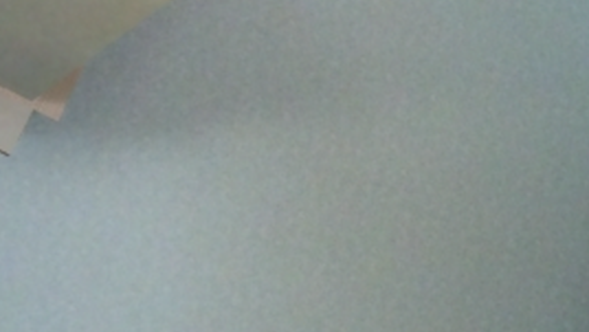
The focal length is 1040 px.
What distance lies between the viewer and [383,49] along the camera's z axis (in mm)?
2519

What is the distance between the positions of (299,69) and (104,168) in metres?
0.52

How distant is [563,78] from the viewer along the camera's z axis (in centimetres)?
270.9

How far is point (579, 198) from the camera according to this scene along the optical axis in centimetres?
270.1

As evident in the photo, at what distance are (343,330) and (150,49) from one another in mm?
781

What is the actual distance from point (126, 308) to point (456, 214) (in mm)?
839

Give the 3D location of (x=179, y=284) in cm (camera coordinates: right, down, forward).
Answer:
(-25.4, 26.1, 228.7)

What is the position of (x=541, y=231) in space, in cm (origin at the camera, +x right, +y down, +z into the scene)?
(60.6, 16.2, 265.2)

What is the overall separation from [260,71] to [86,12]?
1526 mm

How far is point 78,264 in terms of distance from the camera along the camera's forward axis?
2.20 metres

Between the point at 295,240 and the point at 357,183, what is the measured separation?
0.20 m

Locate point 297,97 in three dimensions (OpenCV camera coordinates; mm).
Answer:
(7, -158, 2425)

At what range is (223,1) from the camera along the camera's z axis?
2.37 metres

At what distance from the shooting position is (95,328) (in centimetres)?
221.0

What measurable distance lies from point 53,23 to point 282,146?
4.793 ft

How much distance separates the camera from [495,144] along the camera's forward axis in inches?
103.12

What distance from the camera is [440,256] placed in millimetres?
2540

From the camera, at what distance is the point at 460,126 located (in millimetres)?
2585

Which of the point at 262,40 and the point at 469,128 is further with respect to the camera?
the point at 469,128
